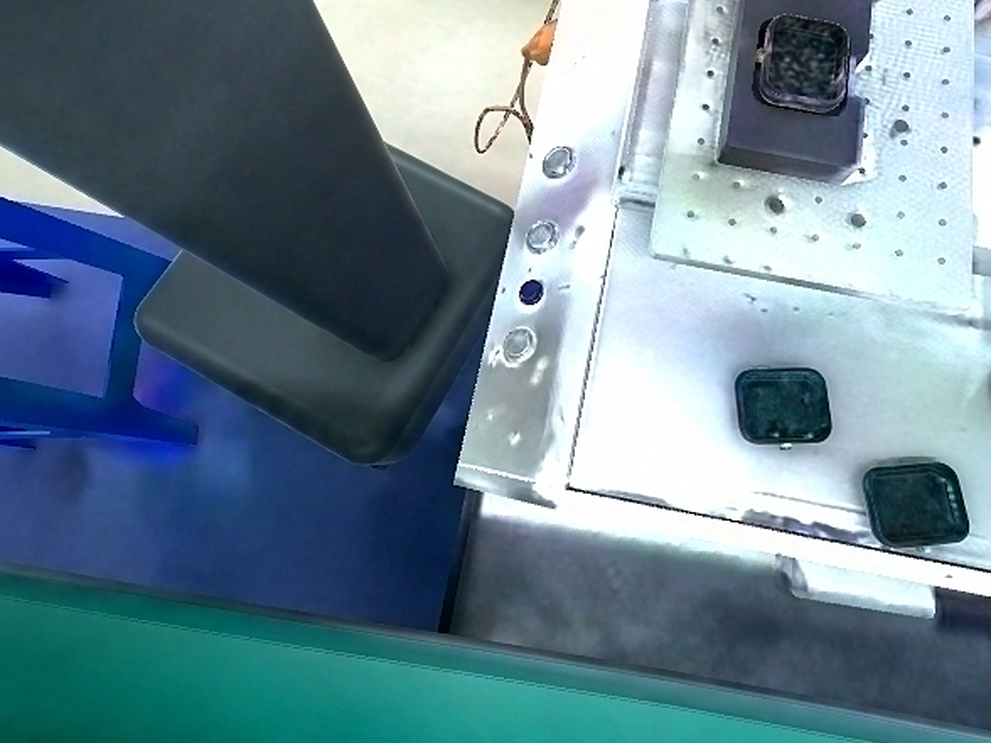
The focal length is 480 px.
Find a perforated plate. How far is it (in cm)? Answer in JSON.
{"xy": [907, 132], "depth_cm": 23.4}
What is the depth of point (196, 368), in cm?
71.1
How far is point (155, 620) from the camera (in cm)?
18.9
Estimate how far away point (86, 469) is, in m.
0.904
